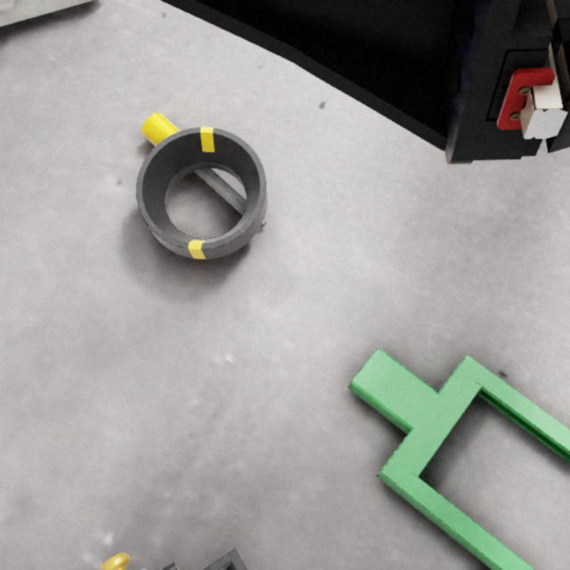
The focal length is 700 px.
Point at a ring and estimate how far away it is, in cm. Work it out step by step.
Pixel: (158, 175)
Endpoints: (136, 193), (268, 193)
Span in the image = 268 - 136 = 132 px
Real span ≈ 6.2 cm
Distance from the camera = focal length * real span / span in the image = 700 * 6.2 / 132 = 32.9 cm
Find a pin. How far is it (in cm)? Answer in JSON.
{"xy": [240, 204], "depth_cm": 35.7}
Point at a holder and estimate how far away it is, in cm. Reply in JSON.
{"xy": [439, 411], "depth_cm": 31.4}
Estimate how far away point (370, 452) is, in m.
0.315
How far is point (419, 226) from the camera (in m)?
0.368
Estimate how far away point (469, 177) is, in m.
0.384
